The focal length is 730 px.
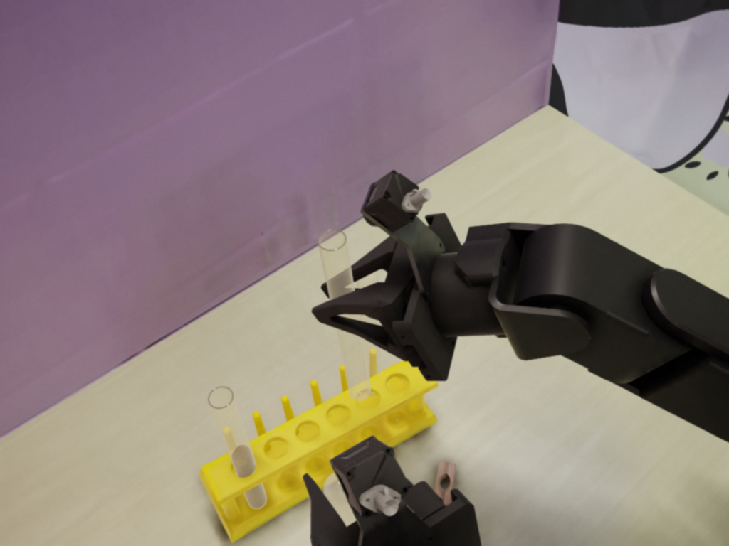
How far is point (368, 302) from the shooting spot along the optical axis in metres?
0.48

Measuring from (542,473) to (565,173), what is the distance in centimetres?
44.4

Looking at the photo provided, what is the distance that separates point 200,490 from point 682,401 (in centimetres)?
47.6

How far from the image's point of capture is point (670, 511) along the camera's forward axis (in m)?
0.70

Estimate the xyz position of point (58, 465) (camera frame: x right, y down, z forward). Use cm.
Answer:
(-31.8, 20.1, 75.8)

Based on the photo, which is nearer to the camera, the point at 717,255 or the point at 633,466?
the point at 633,466

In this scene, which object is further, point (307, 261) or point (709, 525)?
point (307, 261)

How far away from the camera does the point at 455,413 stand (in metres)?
0.78

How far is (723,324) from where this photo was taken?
1.441 ft

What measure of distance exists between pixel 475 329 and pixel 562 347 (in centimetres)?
5.6

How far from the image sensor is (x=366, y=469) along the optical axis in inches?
12.95

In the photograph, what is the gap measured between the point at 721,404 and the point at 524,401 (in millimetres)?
333

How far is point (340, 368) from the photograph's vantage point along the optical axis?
718 millimetres

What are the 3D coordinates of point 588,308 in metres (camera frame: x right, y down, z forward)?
(0.130, 0.021, 0.423)

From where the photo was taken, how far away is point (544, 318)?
1.402 ft

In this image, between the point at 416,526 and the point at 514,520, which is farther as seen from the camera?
the point at 514,520

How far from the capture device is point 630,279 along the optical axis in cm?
44.3

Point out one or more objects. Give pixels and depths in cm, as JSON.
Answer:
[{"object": "clear empty test tube", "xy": [327, 242], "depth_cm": 50.0}]
